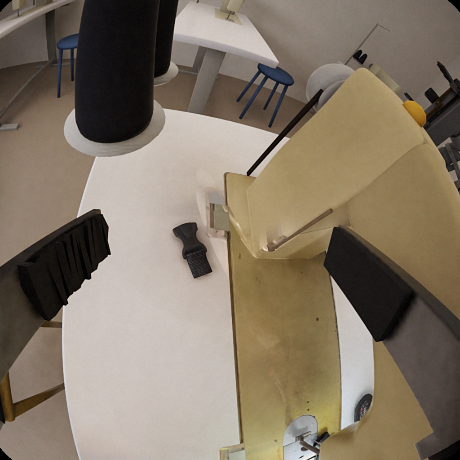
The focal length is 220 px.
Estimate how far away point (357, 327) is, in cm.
31.0
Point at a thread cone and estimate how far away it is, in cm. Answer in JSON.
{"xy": [125, 26], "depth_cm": 6.7}
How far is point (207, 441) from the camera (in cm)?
17.2
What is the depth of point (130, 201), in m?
0.265
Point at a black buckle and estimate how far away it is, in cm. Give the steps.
Pixel: (193, 250)
Edges: (183, 223), (203, 275)
Apparent size = sqrt((203 - 183)^2 + (275 - 223)^2) = 56 px
Physical size: about 6.8 cm
Distance from the camera = focal length * physical size / apparent size = 220 * 6.8 / 56 = 26.7 cm
